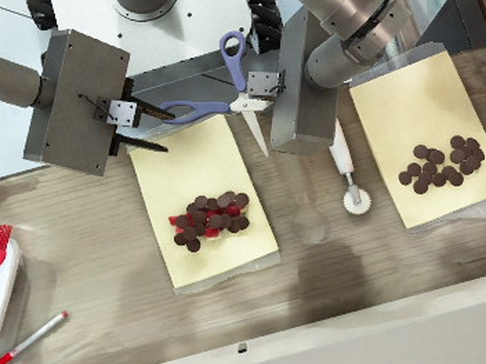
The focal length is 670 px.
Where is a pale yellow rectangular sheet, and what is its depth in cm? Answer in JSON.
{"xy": [178, 184], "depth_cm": 103.4}
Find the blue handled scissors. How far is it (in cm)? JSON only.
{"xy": [236, 72], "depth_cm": 86.4}
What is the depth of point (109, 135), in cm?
76.8
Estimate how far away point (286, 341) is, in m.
0.818
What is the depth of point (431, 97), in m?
1.021
